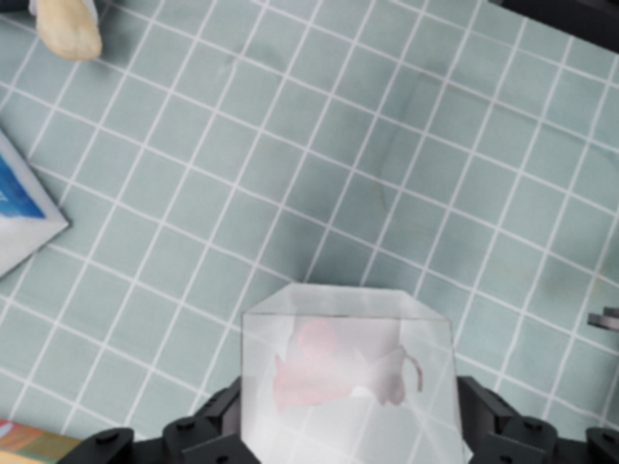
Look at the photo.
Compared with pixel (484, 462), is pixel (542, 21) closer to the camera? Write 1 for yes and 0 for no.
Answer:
0
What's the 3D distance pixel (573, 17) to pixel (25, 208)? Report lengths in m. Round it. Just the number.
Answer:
0.44
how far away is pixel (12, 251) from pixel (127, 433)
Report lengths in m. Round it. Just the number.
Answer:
0.21
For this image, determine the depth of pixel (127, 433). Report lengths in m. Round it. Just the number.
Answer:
0.09
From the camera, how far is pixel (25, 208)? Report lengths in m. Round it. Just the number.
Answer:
0.23
